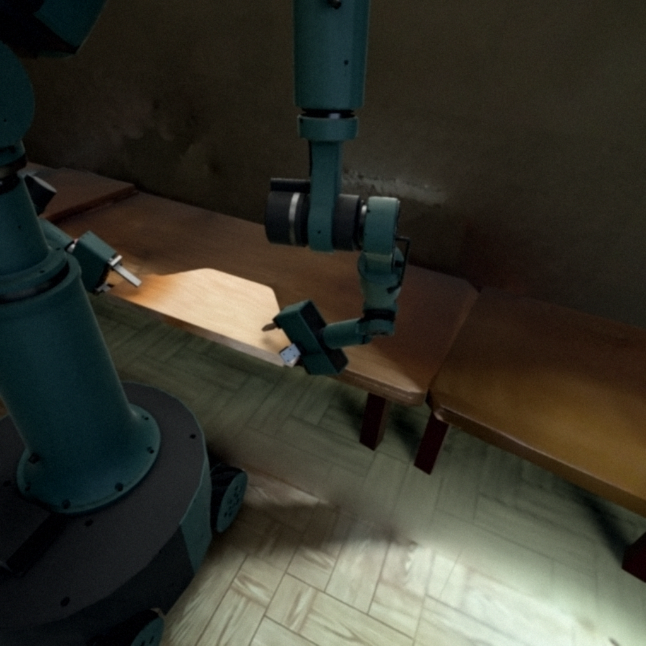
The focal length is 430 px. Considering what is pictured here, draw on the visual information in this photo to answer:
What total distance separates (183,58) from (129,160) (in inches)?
17.47

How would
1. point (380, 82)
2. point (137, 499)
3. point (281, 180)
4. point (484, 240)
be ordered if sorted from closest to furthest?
point (281, 180) < point (137, 499) < point (380, 82) < point (484, 240)

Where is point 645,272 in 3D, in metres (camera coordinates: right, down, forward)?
(0.769, -0.120, 1.027)

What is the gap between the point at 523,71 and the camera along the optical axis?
0.92 meters

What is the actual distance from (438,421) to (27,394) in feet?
2.75

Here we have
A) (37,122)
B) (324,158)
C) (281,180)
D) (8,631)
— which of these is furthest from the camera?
(37,122)

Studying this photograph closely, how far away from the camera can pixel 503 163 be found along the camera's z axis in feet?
3.37

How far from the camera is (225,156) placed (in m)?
1.34

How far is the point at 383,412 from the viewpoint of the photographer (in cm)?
112.4

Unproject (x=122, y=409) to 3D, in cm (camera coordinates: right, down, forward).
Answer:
(-35.6, 15.4, 76.2)

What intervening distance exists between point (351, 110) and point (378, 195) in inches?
32.47

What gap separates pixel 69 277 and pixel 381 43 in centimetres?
85.8

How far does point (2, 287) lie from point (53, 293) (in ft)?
0.18

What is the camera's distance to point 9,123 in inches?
17.89

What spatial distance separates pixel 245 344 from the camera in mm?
912

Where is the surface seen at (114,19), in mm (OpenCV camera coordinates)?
(-601, -874, 1241)

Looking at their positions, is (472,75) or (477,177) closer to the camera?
(472,75)

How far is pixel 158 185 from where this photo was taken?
1.52 metres

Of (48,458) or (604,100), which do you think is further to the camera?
(604,100)

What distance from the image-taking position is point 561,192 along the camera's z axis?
1008 mm

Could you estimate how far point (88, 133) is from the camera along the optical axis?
1.52 meters

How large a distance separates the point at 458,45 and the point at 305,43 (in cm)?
74.9

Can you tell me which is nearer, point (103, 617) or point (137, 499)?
point (103, 617)
